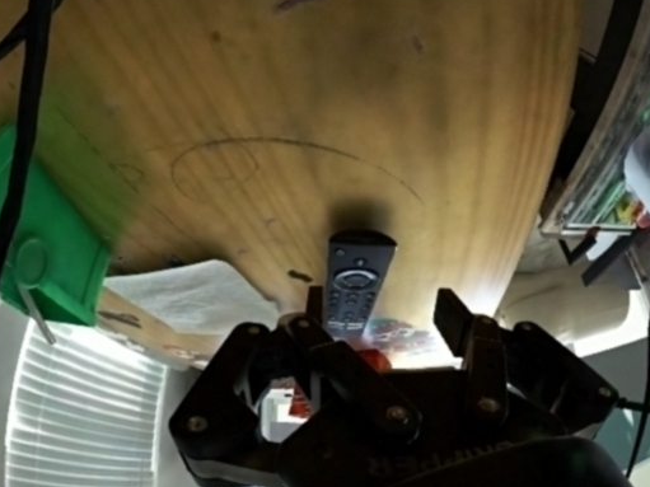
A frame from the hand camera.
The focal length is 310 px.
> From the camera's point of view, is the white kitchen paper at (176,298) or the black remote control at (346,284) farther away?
the white kitchen paper
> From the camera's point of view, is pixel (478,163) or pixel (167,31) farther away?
pixel (478,163)
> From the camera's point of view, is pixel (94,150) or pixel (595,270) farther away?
pixel (595,270)
